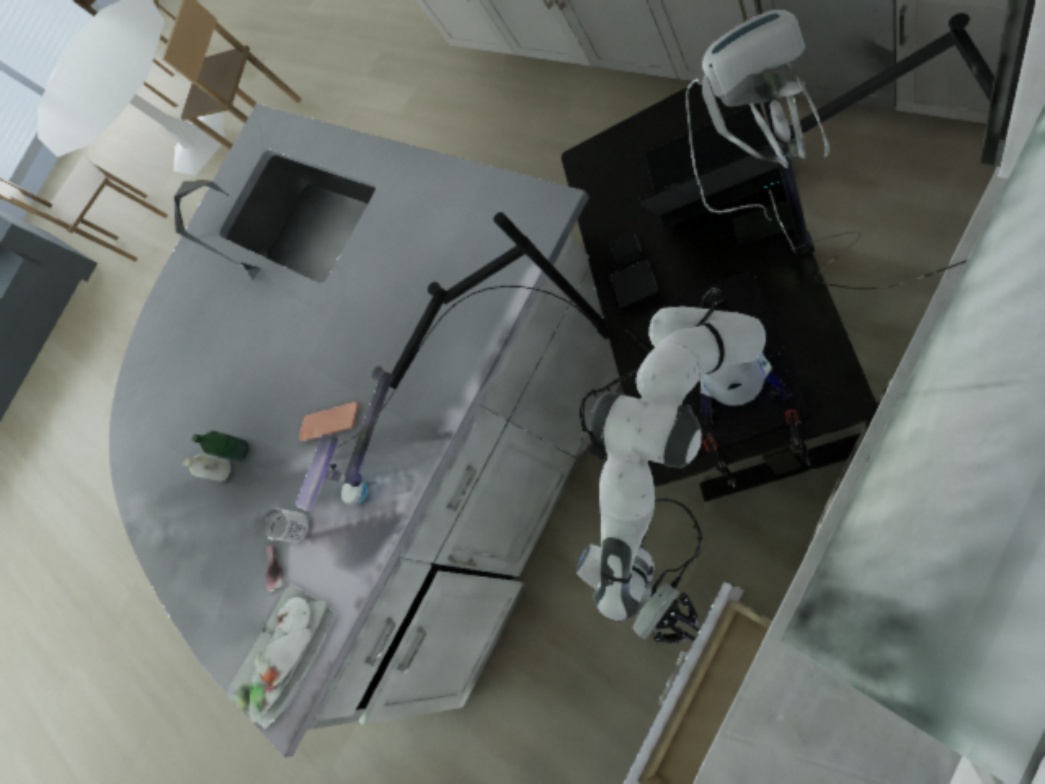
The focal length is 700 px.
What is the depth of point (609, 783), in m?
2.433
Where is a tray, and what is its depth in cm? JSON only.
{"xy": [278, 708], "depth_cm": 200.2}
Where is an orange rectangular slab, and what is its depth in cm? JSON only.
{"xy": [320, 423], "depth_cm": 224.1}
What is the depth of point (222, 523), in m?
2.329
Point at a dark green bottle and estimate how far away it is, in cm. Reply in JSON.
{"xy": [234, 451], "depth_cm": 231.9}
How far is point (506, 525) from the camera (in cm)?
247.7
